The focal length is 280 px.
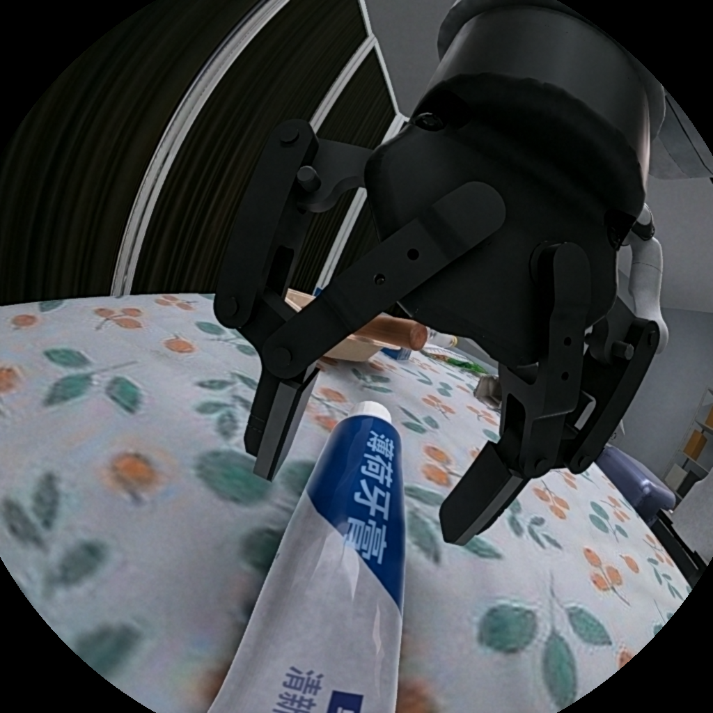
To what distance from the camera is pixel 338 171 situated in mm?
64

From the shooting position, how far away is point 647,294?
18.13 inches

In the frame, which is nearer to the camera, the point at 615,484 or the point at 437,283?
the point at 437,283

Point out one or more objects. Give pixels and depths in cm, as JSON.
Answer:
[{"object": "green snack bag", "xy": [457, 358], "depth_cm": 63.5}]

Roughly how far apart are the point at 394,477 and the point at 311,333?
0.217 ft

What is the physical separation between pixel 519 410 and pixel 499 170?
77 millimetres

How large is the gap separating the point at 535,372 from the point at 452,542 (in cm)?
6.5

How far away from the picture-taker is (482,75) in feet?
0.110

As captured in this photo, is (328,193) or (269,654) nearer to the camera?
(269,654)

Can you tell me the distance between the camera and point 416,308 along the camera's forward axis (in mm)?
66

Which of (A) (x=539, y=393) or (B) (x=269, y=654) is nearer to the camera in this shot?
(B) (x=269, y=654)

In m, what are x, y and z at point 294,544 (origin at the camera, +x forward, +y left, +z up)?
(0.065, 0.017, -0.052)

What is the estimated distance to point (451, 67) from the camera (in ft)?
0.130

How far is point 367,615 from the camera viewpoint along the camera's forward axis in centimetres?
4.8

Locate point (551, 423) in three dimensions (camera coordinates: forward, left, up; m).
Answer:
(0.067, -0.056, -0.019)

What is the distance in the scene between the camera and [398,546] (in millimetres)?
72

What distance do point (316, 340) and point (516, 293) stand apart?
2.00 inches

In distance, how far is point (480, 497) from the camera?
0.081 m
